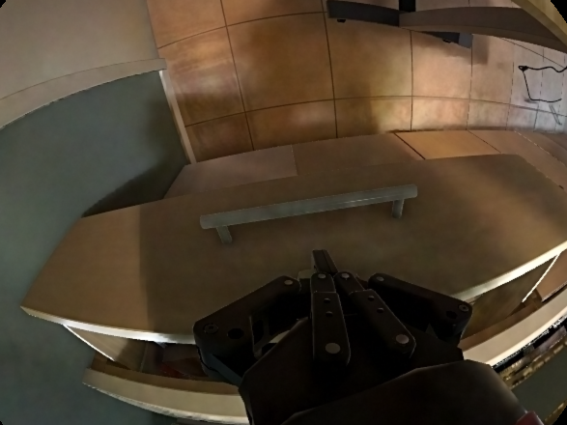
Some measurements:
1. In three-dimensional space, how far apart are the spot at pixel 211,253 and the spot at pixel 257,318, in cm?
12.8 centimetres
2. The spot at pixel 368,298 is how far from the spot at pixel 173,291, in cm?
15.8 centimetres
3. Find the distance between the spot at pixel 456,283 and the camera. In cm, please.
14.0 centimetres
